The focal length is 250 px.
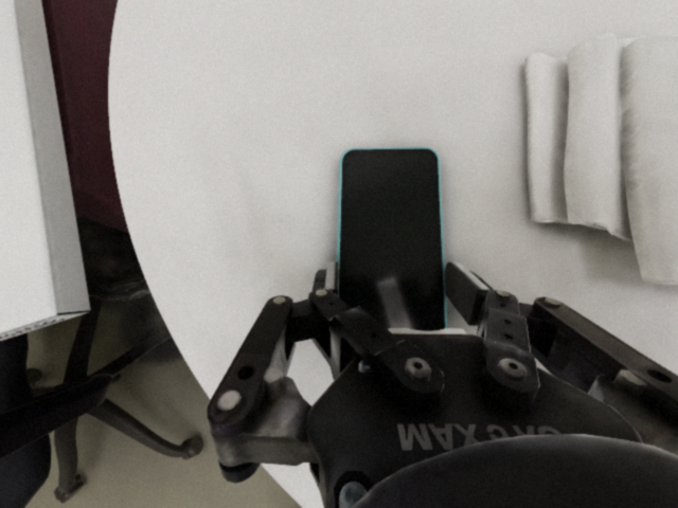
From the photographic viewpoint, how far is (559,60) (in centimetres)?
18.0

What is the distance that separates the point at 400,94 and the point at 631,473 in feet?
0.72

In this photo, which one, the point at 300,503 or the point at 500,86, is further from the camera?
the point at 500,86

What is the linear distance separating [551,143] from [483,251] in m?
0.09

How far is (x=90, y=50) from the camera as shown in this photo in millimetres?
295

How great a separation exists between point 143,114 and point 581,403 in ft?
0.97

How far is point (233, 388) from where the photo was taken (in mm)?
69

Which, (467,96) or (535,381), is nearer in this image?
(535,381)

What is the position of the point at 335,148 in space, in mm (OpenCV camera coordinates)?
(-3, -80, 188)

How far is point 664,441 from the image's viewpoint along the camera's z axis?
0.06 meters

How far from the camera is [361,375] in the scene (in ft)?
0.25

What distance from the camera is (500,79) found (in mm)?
190

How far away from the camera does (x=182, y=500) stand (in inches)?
32.91

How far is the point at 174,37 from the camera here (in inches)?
8.07

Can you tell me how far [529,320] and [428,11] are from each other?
0.24 metres

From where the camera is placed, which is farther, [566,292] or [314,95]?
[314,95]

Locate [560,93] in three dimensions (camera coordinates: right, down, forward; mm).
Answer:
(159, -115, 177)
